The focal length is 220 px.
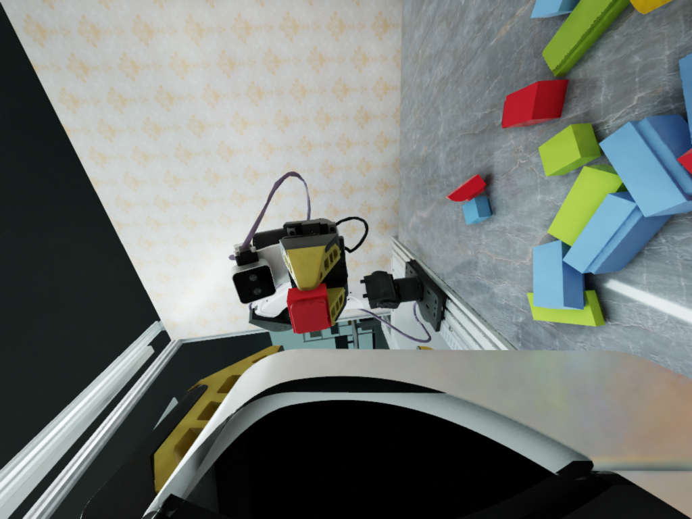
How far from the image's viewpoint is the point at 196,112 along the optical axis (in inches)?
25.18

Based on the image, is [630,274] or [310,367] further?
[630,274]

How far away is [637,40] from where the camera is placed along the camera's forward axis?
6.51 inches

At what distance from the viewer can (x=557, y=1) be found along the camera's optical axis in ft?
0.632

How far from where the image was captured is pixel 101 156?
0.653 m

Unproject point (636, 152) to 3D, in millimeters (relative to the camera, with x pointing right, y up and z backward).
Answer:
(195, 72, -150)

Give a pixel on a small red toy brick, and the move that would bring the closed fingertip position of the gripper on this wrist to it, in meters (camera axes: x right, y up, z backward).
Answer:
[311,311], offset (-0.028, 0.007, -0.049)

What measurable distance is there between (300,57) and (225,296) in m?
0.824

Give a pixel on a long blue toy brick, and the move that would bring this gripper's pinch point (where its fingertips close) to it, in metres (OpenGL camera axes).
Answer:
(615,219), offset (0.198, 0.076, -0.043)

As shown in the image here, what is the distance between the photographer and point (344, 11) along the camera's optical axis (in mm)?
594

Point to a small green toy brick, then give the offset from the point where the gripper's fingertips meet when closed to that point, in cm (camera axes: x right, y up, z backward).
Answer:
(564, 149), offset (19.5, 14.5, -7.9)

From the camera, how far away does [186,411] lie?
7.5 cm

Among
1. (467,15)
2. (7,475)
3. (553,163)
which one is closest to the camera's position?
(553,163)

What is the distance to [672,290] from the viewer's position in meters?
0.162

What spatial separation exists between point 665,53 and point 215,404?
33.7 centimetres

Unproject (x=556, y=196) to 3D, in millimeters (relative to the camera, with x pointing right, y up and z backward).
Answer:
(222, 66, -235)

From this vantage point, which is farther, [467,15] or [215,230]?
[215,230]

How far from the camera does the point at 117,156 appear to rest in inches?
25.88

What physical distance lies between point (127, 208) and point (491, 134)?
38.84 inches

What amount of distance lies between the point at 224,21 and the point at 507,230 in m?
0.827
